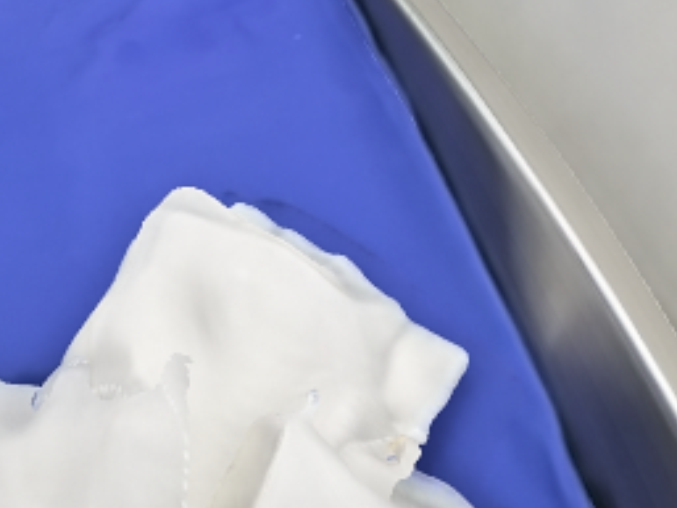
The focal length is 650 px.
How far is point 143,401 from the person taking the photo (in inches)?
5.08

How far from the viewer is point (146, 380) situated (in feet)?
0.426

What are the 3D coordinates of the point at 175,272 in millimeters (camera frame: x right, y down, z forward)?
(-37, 4, 145)

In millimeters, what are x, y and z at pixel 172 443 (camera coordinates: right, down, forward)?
(-34, 38, 127)

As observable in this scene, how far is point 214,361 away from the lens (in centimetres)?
13.9

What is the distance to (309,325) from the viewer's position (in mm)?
141

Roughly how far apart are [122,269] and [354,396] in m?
0.069

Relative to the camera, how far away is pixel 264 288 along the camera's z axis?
5.50 inches

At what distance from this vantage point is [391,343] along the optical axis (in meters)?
0.147

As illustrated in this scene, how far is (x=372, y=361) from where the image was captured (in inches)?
5.70

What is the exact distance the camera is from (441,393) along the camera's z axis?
0.138m

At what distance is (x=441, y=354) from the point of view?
0.144 meters

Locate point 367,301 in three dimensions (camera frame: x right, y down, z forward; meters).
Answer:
(0.007, 0.011, 0.153)
